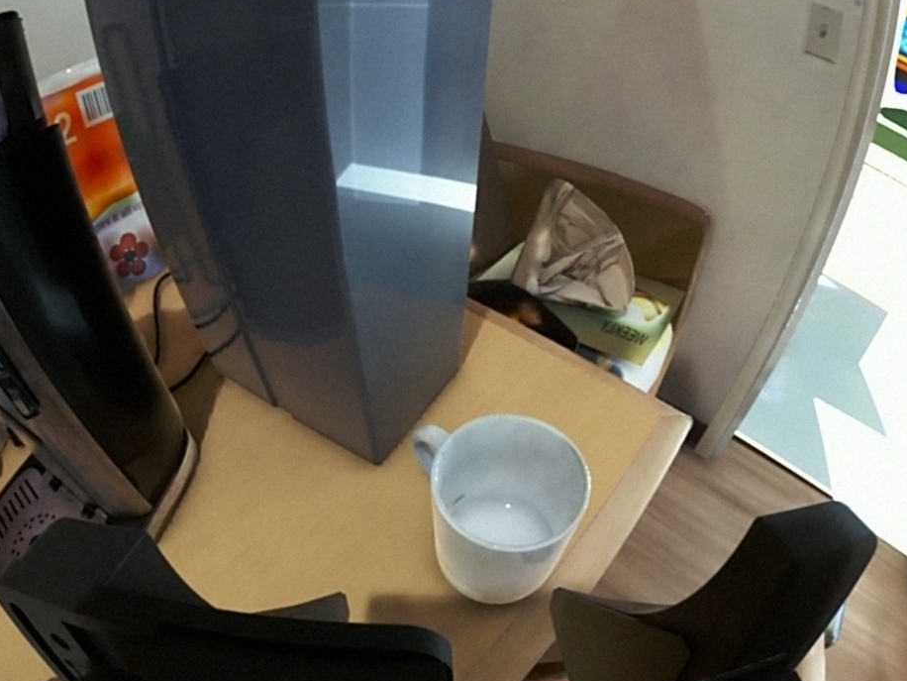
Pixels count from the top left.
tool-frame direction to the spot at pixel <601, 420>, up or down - down
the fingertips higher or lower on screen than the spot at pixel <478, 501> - lower
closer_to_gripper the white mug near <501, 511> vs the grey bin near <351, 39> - the white mug
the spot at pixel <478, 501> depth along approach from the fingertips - 13 centimeters
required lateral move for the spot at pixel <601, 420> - right
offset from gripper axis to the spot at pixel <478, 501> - right: 2 centimeters and down: 5 centimeters
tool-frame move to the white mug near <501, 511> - right: 4 centimeters, down: 6 centimeters and forward: 12 centimeters
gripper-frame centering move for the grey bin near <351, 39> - left: 4 centimeters and up: 19 centimeters
